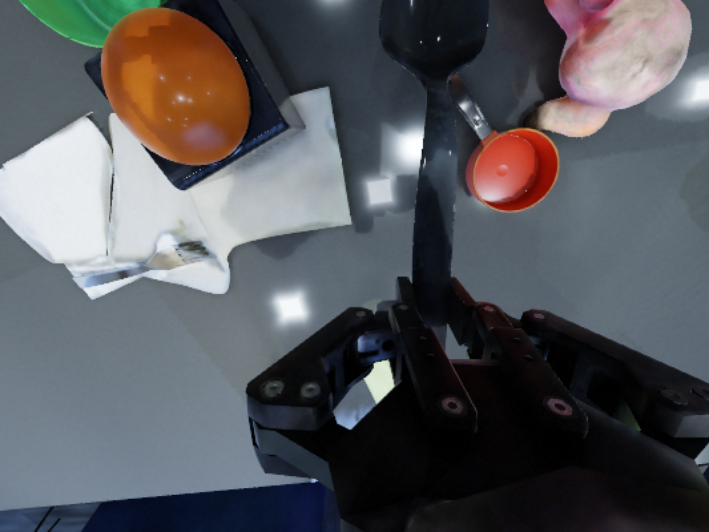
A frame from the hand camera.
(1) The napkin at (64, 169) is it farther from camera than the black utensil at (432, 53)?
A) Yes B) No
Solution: A)
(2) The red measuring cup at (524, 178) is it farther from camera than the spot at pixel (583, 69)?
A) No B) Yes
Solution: B)
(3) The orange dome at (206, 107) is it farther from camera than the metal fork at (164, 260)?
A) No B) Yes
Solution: A)
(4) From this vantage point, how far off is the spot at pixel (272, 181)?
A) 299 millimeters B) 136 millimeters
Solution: A)
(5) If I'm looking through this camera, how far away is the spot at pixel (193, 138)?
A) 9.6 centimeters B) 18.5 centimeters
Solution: B)
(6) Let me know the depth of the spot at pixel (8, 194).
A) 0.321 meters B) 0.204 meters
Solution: A)
